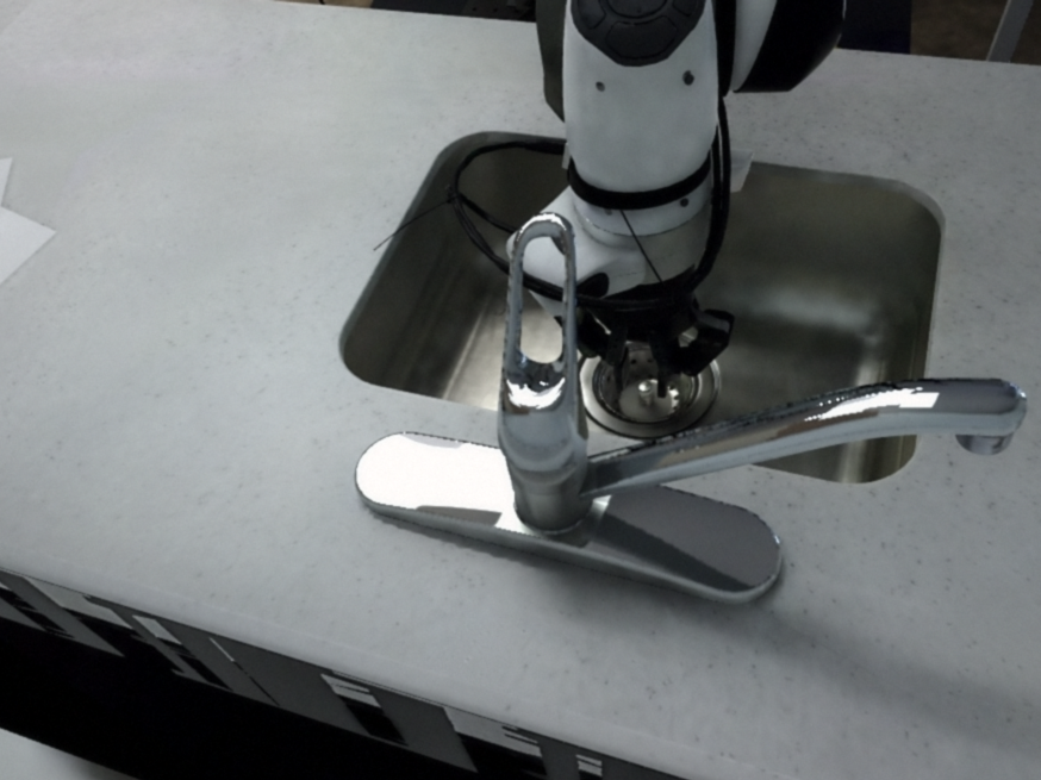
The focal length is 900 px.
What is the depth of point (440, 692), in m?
0.373
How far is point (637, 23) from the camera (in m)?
0.446
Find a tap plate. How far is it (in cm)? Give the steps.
Pixel: (728, 568)
Endpoints: (359, 458), (779, 567)
Size in pixels = sqrt((779 - 359)^2 + (567 - 458)^2) = 434 px
Actual size ≈ 25.4 cm
Depth = focal length * actual size / size in pixels = 900 * 25.4 / 434 = 52.7 cm
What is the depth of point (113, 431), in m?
0.603
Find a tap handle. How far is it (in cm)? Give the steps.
Pixel: (527, 412)
Endpoints: (528, 219), (545, 470)
Size in pixels = sqrt((545 - 528)^2 + (470 - 219)^2) = 252 px
Actual size ≈ 13.0 cm
Depth = focal length * actual size / size in pixels = 900 * 13.0 / 252 = 46.4 cm
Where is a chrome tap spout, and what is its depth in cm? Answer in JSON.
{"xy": [820, 424], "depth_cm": 39.3}
